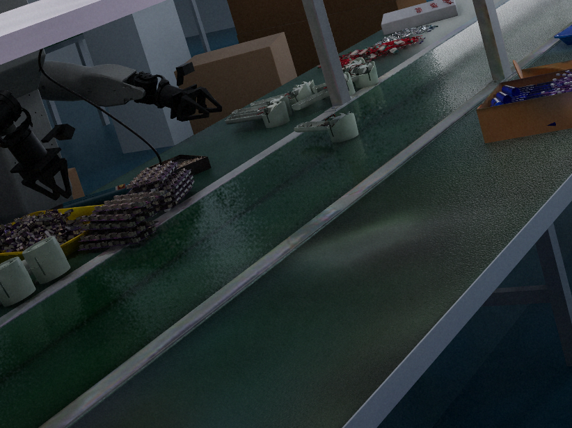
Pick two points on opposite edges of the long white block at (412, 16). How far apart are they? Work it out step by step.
Actual size: about 24.7 cm
Edges: (381, 25), (455, 5)
Size in pixels = sqrt((455 - 381)^2 + (25 - 5)^2) = 77 px
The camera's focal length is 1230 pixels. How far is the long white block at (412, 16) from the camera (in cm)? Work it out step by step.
Distance from the camera = focal length * actual size / size in pixels = 1230 * 24.7 / 77 = 394.6 cm
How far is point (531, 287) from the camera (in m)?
2.975
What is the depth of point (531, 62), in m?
2.906
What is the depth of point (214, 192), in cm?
252.0
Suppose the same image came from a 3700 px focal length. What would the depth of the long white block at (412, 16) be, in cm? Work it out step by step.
Distance from the camera = focal length * actual size / size in pixels = 3700 * 24.7 / 77 = 1186.9 cm
